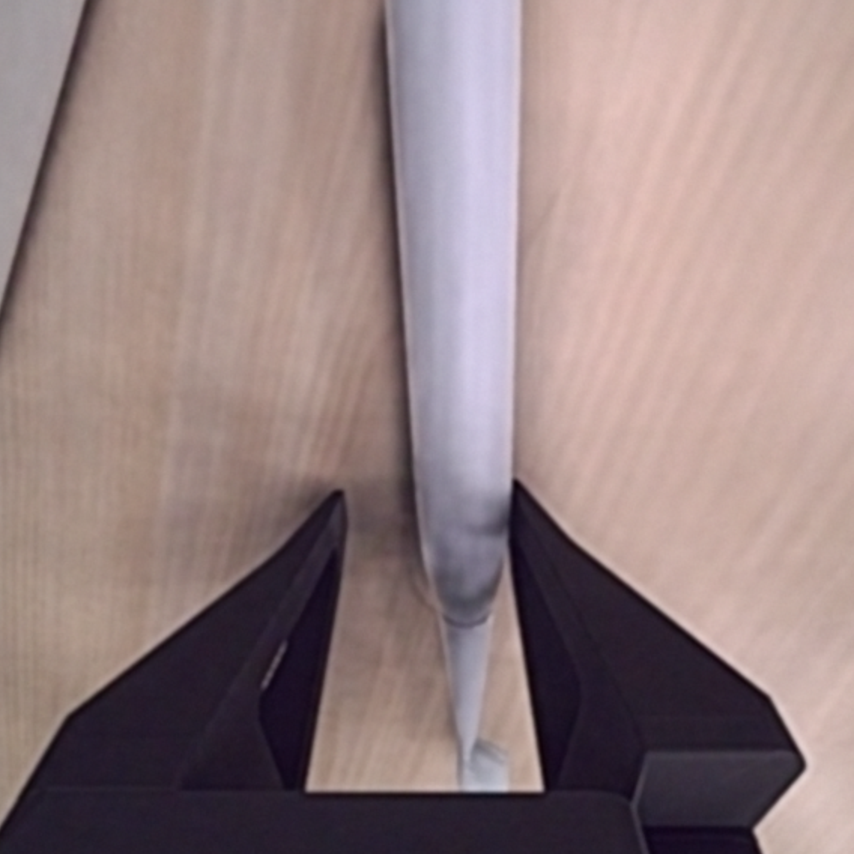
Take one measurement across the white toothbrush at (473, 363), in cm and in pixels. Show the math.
Real size ≈ 2.3 cm
Opposite edges: (407, 363), (514, 363)
Size in pixels = 514 - 407 = 107 px
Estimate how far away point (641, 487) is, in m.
0.13
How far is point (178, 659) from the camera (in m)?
0.07
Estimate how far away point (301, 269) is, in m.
0.11
